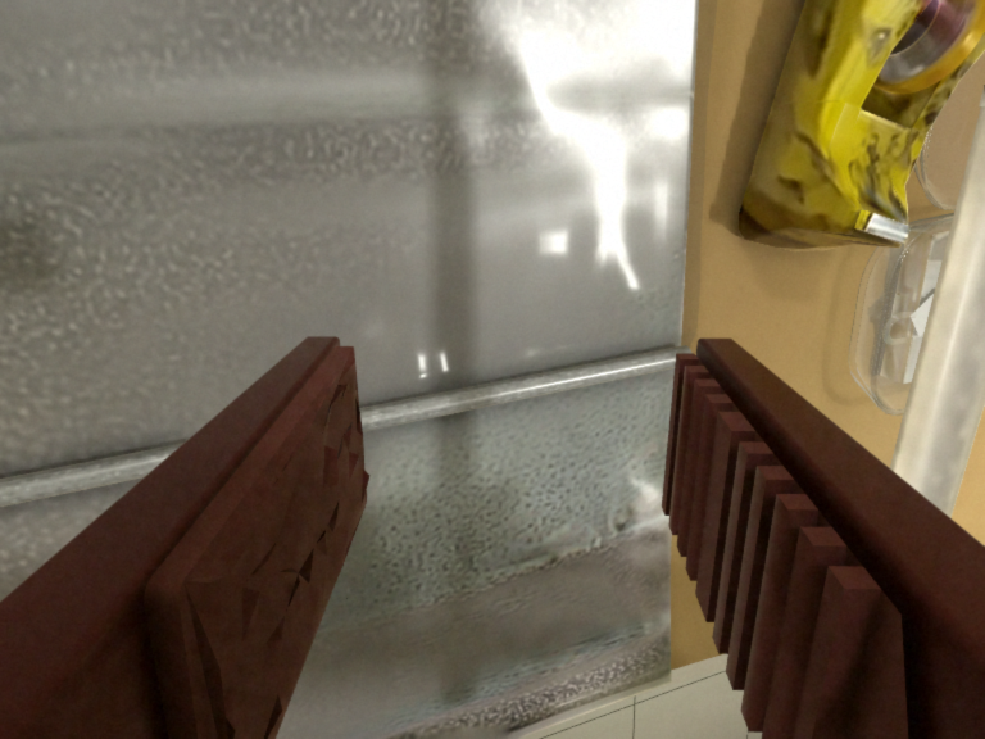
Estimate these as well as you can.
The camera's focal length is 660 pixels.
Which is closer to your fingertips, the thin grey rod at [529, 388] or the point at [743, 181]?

The thin grey rod at [529, 388]

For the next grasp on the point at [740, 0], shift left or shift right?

Right

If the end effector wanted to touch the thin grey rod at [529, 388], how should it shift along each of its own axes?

0.7 cm to the right, then 7.1 cm down, then 18.7 cm forward

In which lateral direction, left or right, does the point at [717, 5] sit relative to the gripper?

Right

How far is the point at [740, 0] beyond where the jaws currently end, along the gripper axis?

23.5 cm

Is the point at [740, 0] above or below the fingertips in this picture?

Above

